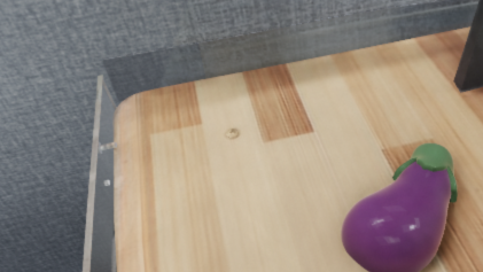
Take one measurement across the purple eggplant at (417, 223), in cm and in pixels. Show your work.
True span ≈ 3.5 cm
Opposite edges: (384, 187), (438, 246)
Span in the image = sqrt((438 - 384)^2 + (246 - 187)^2) = 80 px
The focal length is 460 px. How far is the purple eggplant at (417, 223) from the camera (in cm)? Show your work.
Depth = focal length * true span / span in the image = 460 * 3.5 / 80 = 20.1 cm
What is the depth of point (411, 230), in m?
0.19
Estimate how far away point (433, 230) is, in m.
0.20
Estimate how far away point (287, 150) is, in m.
0.25
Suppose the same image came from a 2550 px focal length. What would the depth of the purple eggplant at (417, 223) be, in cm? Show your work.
Depth = focal length * true span / span in the image = 2550 * 3.5 / 80 = 111.6 cm
